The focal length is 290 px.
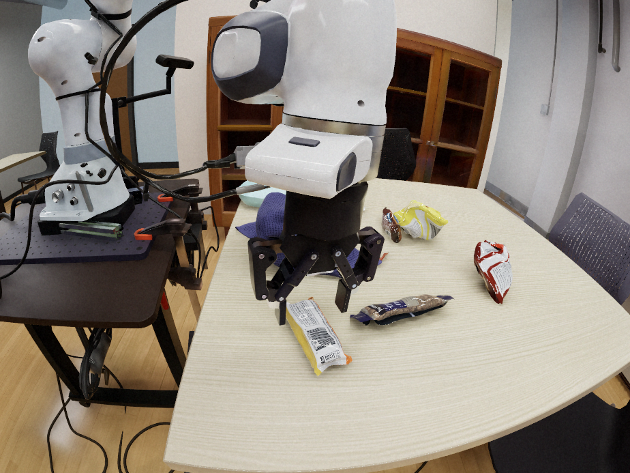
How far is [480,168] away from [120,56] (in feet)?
6.578

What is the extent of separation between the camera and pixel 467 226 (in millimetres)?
712

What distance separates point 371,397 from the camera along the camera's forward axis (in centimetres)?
27.7

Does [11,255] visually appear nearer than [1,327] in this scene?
Yes

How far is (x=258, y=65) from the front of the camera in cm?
19.4

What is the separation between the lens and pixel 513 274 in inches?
20.32

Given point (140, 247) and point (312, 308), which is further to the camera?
point (140, 247)

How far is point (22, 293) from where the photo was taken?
0.297 m

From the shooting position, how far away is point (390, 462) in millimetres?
209

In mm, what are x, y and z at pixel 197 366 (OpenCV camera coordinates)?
(-135, 149, 292)

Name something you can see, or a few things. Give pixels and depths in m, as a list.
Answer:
- brown snack packet [396, 234]: 0.584 m
- red white snack bag [497, 277]: 0.432 m
- snack bar [404, 307]: 0.374 m

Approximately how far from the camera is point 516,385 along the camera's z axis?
10.92 inches

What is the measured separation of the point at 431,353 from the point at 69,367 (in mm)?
1083

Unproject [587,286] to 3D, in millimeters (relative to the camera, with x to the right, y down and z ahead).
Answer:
(667, 117, 481)

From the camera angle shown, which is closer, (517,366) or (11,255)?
(517,366)

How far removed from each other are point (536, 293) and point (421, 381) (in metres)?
0.363

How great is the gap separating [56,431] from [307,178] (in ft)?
4.295

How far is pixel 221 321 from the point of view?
1.189 feet
